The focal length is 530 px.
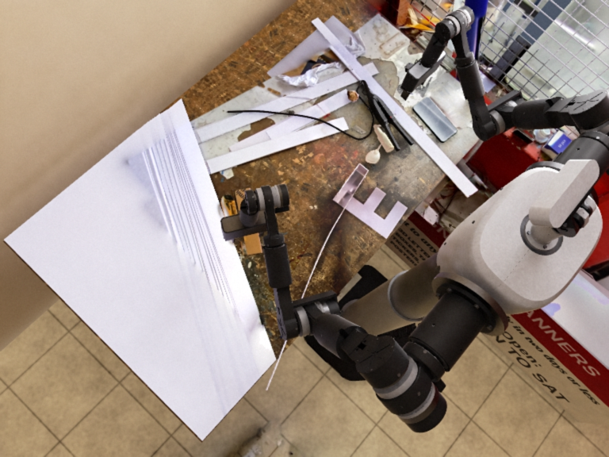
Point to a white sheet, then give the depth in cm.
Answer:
(128,282), 153.6 cm

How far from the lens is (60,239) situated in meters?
1.544

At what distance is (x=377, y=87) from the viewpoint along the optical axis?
185.3 centimetres

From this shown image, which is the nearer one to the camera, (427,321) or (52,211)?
(427,321)

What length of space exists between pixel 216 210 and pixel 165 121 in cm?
34.1

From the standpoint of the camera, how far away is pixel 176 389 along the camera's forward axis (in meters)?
1.472

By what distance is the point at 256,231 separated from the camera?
1467mm

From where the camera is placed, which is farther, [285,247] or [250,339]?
[250,339]

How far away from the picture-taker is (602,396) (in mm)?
2262

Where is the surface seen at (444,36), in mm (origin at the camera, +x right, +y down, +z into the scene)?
(386, -529, 1463)

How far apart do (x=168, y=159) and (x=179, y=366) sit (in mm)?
636

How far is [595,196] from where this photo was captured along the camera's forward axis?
45.07 inches

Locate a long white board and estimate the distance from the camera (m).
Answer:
[350,61], 1.868 m

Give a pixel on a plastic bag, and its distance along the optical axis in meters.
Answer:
(305, 63), 1.828 meters

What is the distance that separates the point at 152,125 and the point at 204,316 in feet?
2.066

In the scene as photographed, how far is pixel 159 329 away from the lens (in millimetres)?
1510

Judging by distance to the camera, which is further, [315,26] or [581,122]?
[315,26]

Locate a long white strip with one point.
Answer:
(232, 156)

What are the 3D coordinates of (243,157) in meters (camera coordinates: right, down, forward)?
(-0.199, -0.230, 1.716)

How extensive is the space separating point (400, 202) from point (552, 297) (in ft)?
2.520

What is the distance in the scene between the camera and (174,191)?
1638mm
